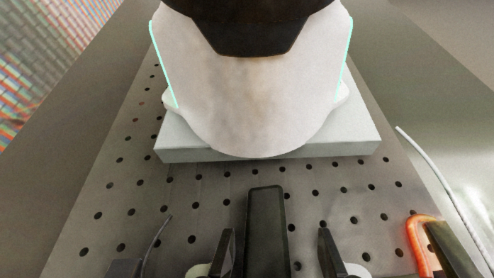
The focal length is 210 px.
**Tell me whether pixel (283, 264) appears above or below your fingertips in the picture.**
Below

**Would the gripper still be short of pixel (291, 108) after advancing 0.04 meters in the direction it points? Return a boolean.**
False

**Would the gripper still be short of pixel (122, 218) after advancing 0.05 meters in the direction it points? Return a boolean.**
False

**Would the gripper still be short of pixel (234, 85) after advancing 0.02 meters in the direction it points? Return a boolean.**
False

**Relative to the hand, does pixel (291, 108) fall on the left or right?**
right

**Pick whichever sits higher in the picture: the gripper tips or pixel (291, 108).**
Pixel (291, 108)

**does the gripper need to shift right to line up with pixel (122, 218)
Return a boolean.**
False

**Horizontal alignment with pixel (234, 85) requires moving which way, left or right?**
left

